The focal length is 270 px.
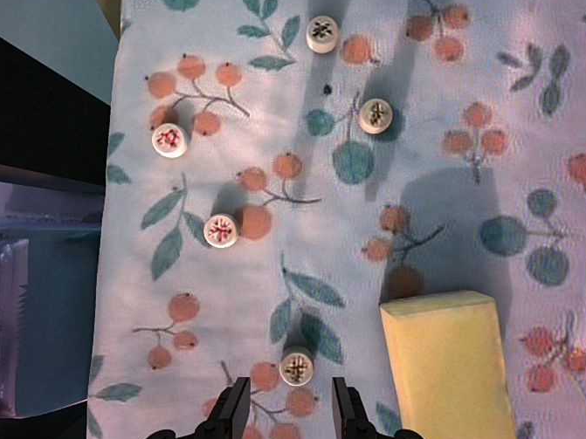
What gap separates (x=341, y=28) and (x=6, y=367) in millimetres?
515

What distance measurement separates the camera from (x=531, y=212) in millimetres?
193

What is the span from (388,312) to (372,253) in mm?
44

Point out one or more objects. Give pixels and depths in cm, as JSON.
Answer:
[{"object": "yellow sponge", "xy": [429, 349], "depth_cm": 16.5}]

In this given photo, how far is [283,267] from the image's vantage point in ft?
0.657

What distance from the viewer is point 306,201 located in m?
0.201

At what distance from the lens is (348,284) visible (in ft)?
0.650

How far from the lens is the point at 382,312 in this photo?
0.185 meters

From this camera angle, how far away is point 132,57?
21.0 cm

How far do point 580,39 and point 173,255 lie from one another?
0.356m

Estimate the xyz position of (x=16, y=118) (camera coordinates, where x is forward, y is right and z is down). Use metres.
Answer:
(0.325, -0.322, -0.119)

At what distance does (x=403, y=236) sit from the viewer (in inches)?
7.77

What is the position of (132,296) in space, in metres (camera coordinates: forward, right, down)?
(0.202, -0.116, 0.056)

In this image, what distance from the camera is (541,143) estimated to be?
0.638ft

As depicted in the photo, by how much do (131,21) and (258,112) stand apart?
12.3 cm
